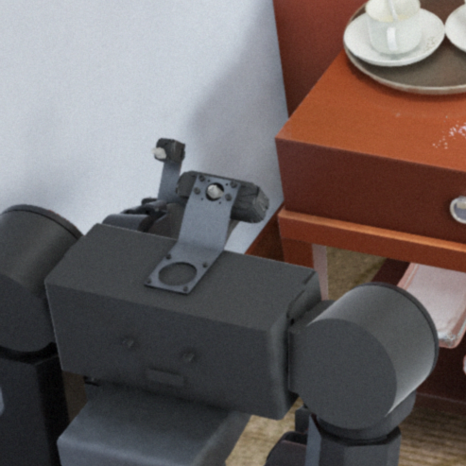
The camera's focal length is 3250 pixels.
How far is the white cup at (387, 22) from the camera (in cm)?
431.2
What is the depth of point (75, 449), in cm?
330.0
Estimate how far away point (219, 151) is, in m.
4.545
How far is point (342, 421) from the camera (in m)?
3.264
